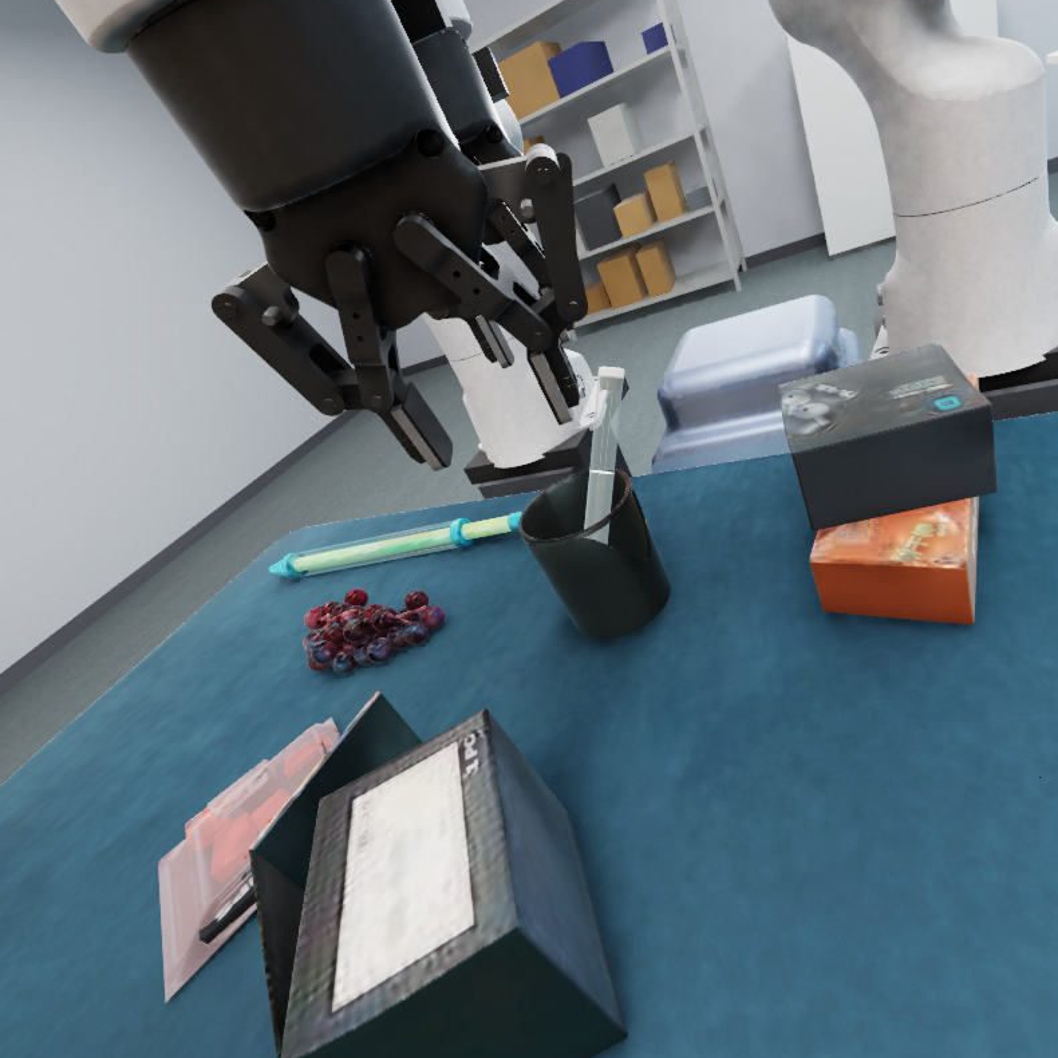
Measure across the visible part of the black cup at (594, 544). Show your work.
Actual size: about 12.7 cm
Edges: (561, 479), (637, 630)
Apparent size = sqrt((637 - 561)^2 + (630 - 479)^2) = 169 px
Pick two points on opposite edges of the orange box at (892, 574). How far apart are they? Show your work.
Actual size: about 6.2 cm
Edges: (891, 617), (894, 514)
Apparent size = sqrt((894 - 891)^2 + (617 - 514)^2) = 103 px
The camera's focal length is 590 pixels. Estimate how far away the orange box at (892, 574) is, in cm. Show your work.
Depth = focal length * actual size / apparent size = 590 * 6.2 / 103 = 35.5 cm
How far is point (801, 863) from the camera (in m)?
0.265
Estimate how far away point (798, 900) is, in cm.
25.3
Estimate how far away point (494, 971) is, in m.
0.197
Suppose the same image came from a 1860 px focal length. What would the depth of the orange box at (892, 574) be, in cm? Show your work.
Depth = focal length * actual size / apparent size = 1860 * 6.2 / 103 = 112.0 cm
